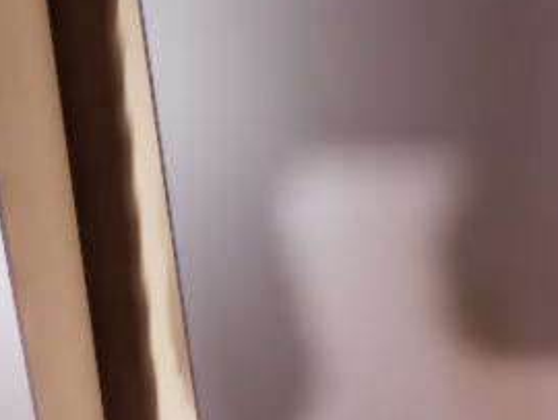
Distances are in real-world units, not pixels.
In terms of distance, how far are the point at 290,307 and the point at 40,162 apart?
2.6 cm

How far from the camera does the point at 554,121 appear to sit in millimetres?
109

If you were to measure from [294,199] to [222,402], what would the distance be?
0.023 metres

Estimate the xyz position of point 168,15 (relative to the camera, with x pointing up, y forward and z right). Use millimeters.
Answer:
(13, 106, -8)

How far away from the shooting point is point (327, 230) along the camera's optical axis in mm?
117

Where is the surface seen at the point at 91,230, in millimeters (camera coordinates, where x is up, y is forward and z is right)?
(-2, 148, -18)

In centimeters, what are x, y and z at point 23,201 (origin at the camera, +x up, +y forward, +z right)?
(0.1, 12.5, -2.1)

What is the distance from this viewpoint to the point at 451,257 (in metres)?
0.117

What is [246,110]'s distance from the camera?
110 mm

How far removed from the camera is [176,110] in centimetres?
11.1

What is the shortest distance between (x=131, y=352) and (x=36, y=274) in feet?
0.099

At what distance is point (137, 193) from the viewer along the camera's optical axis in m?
0.145

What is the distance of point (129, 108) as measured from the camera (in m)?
0.139

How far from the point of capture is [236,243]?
11.8 cm

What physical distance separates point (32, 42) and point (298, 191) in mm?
28

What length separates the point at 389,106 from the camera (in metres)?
0.109

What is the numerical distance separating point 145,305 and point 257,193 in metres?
0.042
